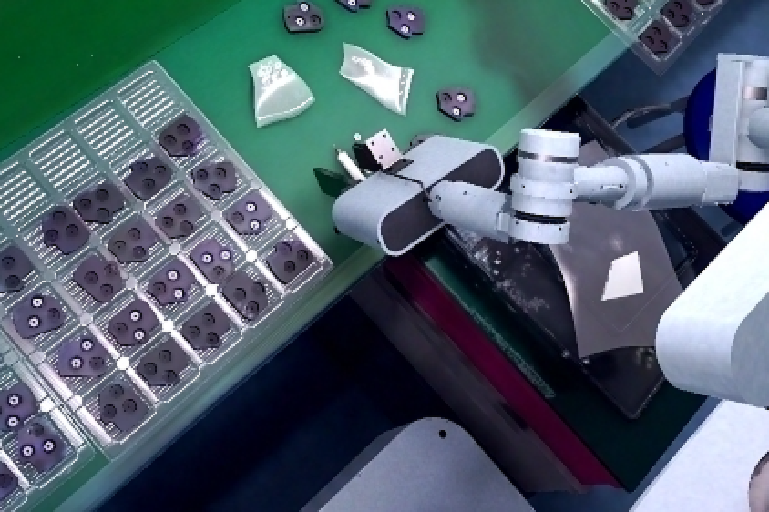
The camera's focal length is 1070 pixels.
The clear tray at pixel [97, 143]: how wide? Roughly 30 cm
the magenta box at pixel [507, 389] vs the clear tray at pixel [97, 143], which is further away The magenta box
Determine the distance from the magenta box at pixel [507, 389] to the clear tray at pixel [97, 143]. Roughly 67 cm
